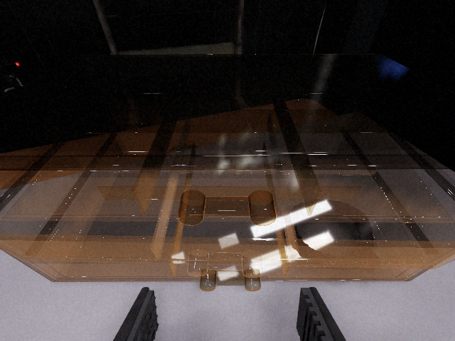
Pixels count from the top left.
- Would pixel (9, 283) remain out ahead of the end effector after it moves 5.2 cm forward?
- No.
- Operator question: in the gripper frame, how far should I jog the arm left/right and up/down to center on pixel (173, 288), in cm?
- 4 cm left, 2 cm down.
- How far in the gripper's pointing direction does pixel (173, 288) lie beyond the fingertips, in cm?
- 3 cm.
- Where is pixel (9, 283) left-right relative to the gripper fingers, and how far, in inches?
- 6 in left.
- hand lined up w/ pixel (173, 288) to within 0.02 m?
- No.
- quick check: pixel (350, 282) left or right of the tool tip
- Right.
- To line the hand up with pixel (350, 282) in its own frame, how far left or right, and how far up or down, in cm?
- 8 cm right, 2 cm down.
